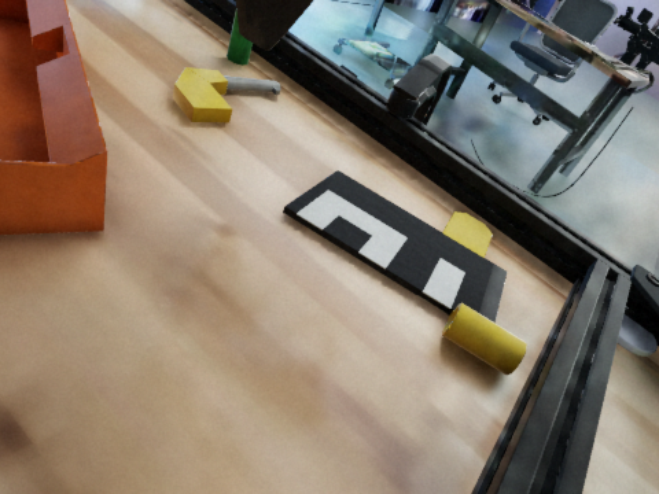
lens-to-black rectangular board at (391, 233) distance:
0.199 m
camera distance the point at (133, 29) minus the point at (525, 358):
0.105 m
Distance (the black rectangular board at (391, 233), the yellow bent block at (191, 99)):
0.116 m
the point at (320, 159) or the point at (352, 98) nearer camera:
the point at (320, 159)
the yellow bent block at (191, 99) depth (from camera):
0.220 m
